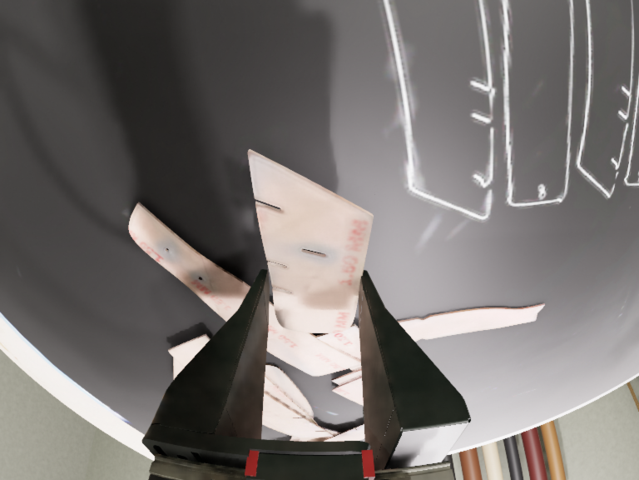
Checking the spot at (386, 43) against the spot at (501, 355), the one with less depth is the spot at (386, 43).
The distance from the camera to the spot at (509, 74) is 11.6 cm.
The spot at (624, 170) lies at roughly 14.4 cm from the camera.
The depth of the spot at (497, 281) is 19.8 cm.
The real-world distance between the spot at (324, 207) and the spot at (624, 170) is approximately 21.7 cm.
